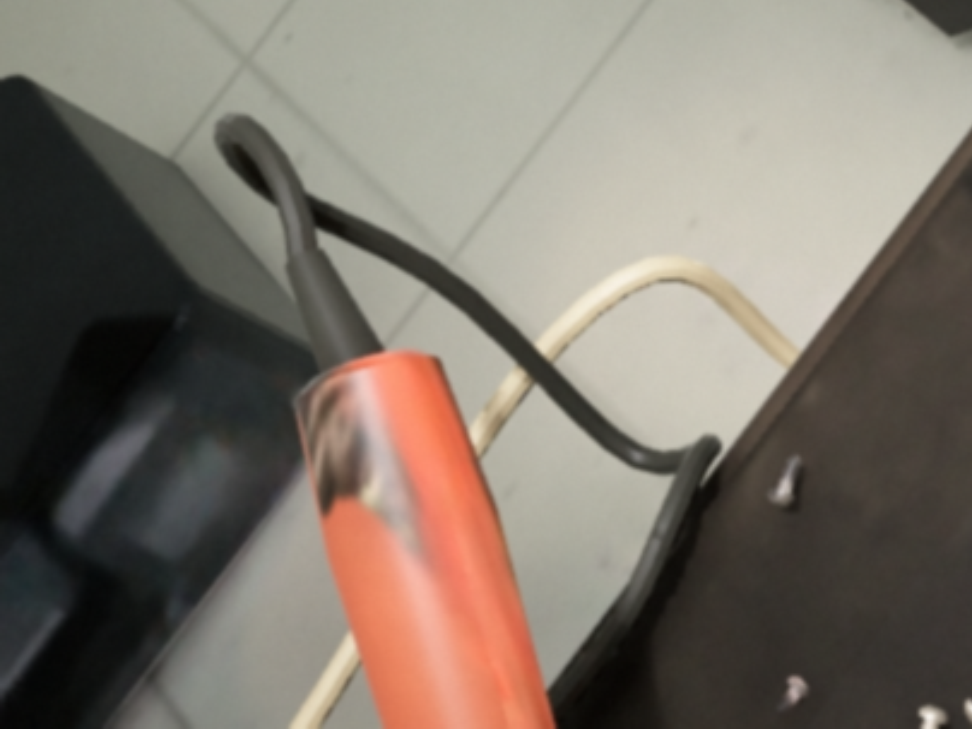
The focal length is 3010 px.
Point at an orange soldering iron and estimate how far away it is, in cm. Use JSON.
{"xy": [412, 513], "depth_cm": 48.8}
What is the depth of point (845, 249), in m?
1.61
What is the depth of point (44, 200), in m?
1.82
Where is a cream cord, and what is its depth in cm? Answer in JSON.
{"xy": [573, 316], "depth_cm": 63.7}
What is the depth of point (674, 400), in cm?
163.8
